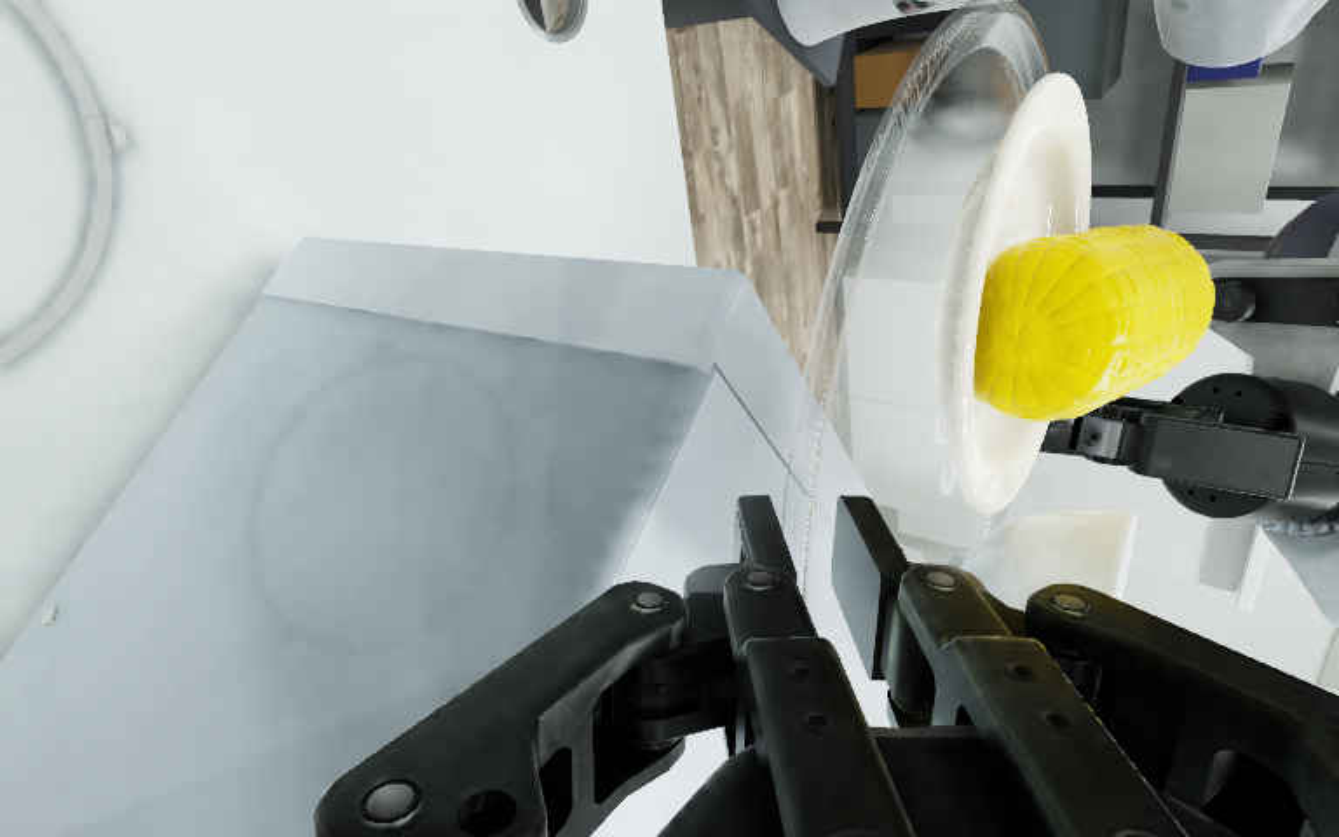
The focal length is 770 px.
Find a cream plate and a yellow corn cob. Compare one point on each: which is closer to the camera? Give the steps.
Cream plate: at (1045, 187), depth ~ 27.2 cm
Yellow corn cob: at (1078, 330), depth ~ 17.7 cm
Comparison: 17.7 < 27.2
Answer: yellow corn cob
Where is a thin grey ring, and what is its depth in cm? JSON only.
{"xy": [95, 128], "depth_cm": 29.6}
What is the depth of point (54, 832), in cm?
23.3
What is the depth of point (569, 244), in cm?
52.8
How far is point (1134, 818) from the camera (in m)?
0.071
